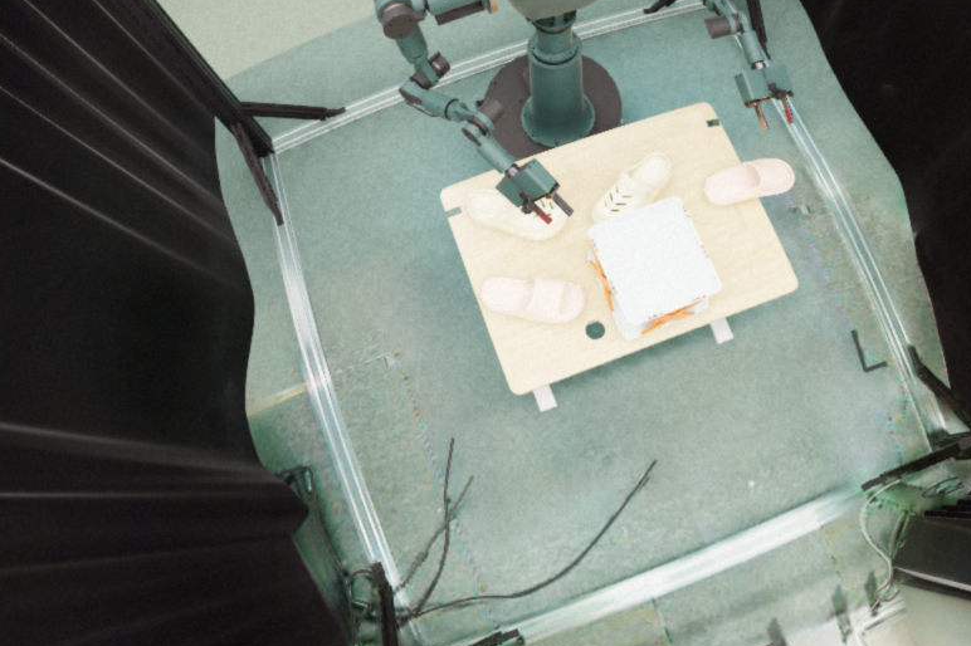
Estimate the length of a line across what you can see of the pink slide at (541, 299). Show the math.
Real span ≈ 26.1 cm
Edges: (480, 293), (583, 304)
Apparent span = √((583 − 480)² + (304 − 293)²) = 104 px
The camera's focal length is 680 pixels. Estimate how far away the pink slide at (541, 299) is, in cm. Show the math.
Distance from the camera = focal length × real span ÷ apparent span = 680 × 26.1 ÷ 104 = 170.7 cm
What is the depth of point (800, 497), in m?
2.27
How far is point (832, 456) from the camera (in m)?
2.28
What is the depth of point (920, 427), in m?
2.30
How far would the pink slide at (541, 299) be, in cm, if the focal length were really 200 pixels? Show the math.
Distance from the camera = focal length × real span ÷ apparent span = 200 × 26.1 ÷ 104 = 50.2 cm
